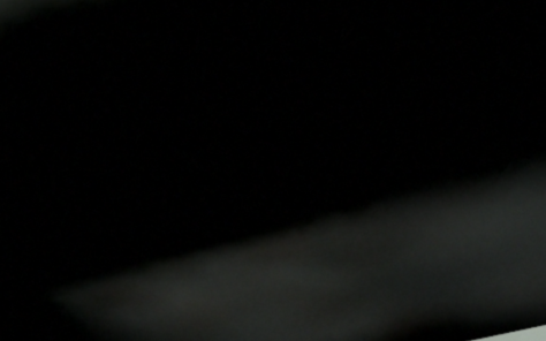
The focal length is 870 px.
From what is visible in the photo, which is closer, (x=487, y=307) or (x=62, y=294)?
(x=62, y=294)

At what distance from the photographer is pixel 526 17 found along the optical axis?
1.620 m

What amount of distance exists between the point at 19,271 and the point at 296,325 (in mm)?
784

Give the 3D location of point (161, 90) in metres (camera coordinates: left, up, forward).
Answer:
(0.217, 0.156, 1.699)

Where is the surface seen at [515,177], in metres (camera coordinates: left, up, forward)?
(-0.560, -0.017, 2.007)

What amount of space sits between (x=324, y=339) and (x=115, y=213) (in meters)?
0.845

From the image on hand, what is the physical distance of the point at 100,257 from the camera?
2133 mm

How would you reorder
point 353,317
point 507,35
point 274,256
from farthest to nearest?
point 353,317
point 274,256
point 507,35

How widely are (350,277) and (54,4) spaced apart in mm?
1127

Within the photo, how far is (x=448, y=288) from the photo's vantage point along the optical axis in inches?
93.52

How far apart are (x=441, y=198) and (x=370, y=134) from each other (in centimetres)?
31.2

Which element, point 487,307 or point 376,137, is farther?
point 487,307

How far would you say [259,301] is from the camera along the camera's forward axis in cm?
235.2

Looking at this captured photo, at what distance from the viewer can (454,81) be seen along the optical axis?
5.706ft

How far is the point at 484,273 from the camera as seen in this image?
7.638 feet

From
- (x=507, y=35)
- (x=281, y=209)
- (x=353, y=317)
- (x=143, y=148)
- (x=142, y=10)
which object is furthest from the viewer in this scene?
(x=353, y=317)

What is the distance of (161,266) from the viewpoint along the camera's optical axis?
2.185 meters

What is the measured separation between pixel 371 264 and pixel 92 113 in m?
0.876

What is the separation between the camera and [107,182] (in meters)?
1.909

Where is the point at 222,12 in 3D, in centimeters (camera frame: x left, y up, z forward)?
(9.0, 28.4, 155.5)

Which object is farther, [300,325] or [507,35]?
[300,325]

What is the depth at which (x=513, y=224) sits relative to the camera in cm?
215.4

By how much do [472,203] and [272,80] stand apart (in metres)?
0.657
